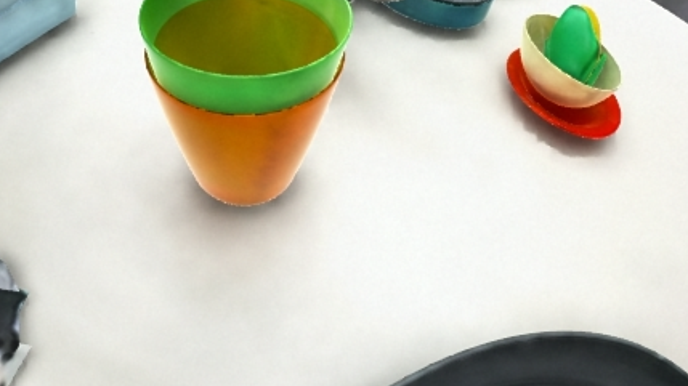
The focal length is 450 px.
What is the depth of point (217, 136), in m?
0.16
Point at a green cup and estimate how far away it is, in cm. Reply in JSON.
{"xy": [196, 23], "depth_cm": 19.2}
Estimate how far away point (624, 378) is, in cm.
14.2
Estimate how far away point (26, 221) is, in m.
0.20
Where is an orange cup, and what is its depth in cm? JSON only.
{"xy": [249, 143], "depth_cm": 15.8}
